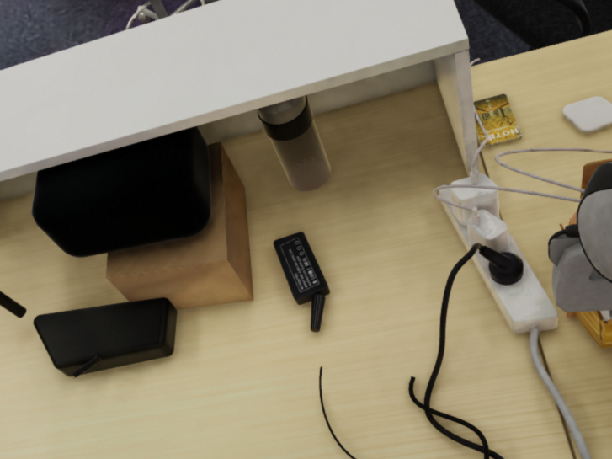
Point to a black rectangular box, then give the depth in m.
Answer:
[125,338], 0.895 m

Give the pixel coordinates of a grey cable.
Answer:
[542,373]

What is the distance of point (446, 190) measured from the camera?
2.981 feet

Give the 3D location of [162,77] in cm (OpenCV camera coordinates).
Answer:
(-18.1, -19.1, 85.9)

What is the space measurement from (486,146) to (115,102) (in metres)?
0.50

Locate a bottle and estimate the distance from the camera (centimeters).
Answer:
(299, 154), 93.4 centimeters

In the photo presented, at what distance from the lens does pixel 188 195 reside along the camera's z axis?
81.2 cm

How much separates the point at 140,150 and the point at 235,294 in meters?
0.23

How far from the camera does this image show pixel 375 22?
81.2 centimetres

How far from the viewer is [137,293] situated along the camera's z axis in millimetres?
908

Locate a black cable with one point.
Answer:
(429, 388)

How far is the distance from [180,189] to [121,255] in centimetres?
15.2

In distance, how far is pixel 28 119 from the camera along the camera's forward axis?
0.89 m

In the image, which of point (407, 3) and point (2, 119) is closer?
point (407, 3)

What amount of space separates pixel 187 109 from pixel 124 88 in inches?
4.42

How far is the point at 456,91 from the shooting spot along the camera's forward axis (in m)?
0.84

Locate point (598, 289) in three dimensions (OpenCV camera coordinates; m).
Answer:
(0.269, 0.055, 0.653)

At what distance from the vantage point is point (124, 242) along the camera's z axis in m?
0.86

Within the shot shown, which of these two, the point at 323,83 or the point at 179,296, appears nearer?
the point at 323,83

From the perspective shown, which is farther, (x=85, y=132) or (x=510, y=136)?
(x=510, y=136)

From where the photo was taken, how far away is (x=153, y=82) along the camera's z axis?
2.818 feet

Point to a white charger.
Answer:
(492, 236)

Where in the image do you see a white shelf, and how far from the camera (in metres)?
(183, 65), 0.862 metres
